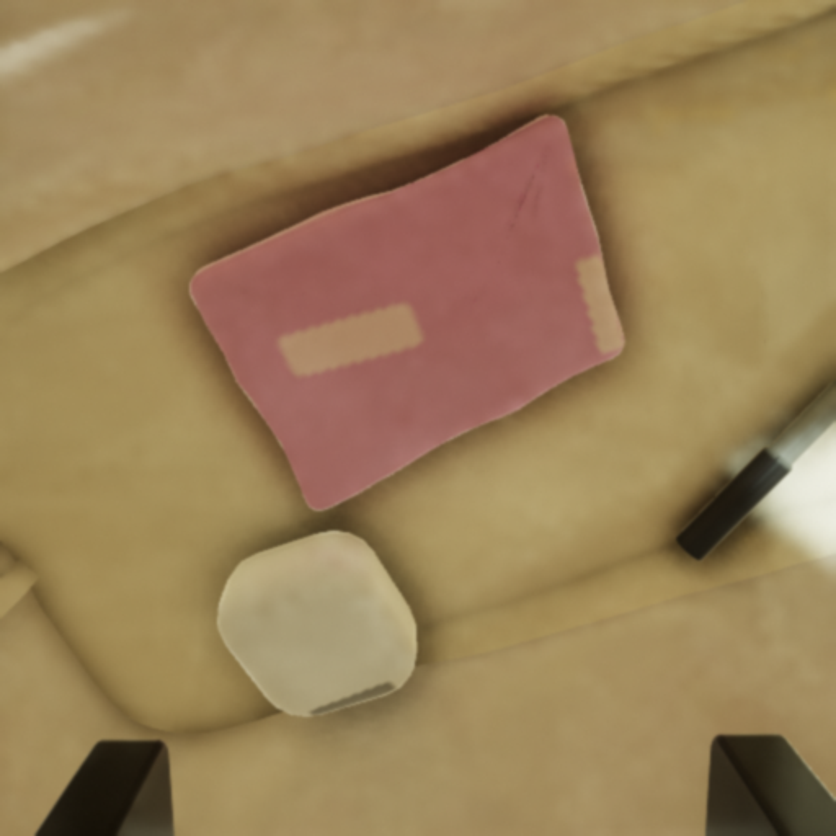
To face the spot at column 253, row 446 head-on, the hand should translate 4.1 cm left and 2.0 cm up.
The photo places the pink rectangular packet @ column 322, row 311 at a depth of 15.5 cm.
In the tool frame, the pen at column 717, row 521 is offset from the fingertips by 6.7 cm right, 0.3 cm up and 9.3 cm forward.
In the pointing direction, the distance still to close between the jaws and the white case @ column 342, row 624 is 8.1 cm.
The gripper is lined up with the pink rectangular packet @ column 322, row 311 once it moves 2.2 cm left and 5.2 cm up.
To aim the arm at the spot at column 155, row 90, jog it 3.6 cm left and 8.2 cm up.
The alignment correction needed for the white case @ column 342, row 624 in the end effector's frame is 2.0 cm left and 1.7 cm down.
